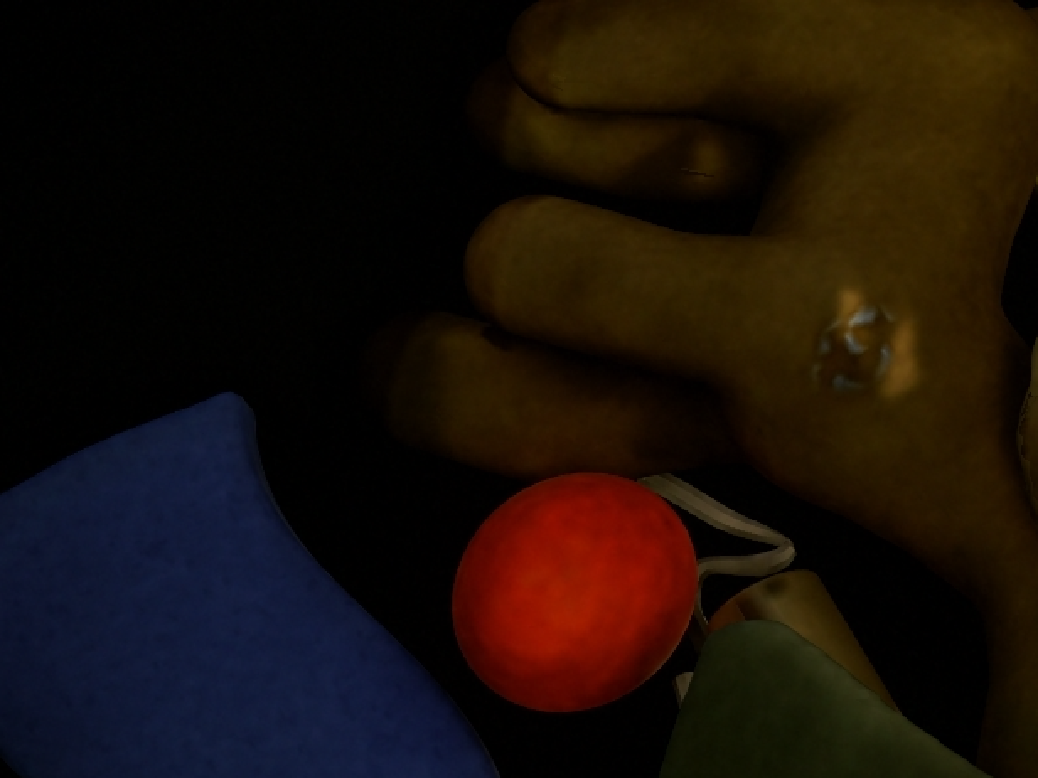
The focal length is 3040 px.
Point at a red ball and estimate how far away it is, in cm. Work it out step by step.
Location: (602, 573)
Edges: (451, 592), (695, 592)
Size in the image = 695 - 451 = 244 px
Physical size ≈ 4.4 cm
Distance from the camera = focal length * physical size / size in the image = 3040 * 4.4 / 244 = 54.8 cm
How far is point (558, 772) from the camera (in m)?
0.56
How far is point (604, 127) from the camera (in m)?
0.60
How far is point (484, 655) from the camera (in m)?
0.54
